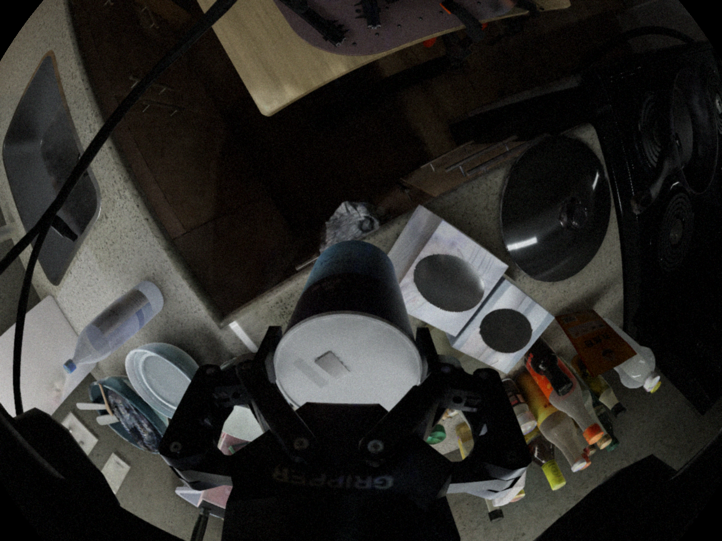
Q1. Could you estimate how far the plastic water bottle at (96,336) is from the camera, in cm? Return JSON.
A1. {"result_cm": 29.5}

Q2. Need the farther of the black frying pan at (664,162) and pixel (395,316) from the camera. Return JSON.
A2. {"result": "black frying pan at (664,162)"}

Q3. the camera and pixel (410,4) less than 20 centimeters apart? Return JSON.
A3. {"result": false}

